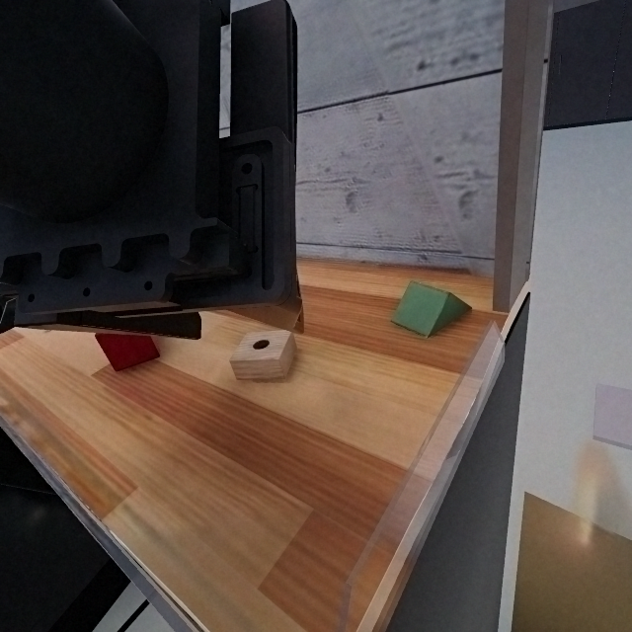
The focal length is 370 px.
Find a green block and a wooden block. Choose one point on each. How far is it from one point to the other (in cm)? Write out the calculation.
Green block: at (418, 306), depth ≈ 21.9 cm
Wooden block: at (259, 352), depth ≈ 20.5 cm
Offset in the image plane ≈ 9.4 cm
Depth offset = 21.9 − 20.5 = 1.4 cm
Total distance = √(offset in the image plane² + depth offset²) = √(9.4² + 1.4²) = 9.5 cm
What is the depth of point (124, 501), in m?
0.154
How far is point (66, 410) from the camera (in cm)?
21.8
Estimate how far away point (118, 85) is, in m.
0.080
